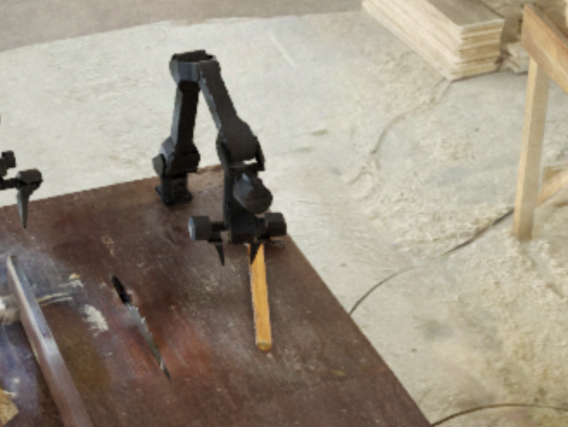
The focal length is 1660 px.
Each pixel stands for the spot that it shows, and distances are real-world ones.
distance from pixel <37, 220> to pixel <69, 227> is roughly seven centimetres
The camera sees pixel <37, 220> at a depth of three hundred fifty centimetres.
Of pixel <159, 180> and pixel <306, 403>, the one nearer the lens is pixel <306, 403>.
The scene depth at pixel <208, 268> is three hundred forty centimetres.
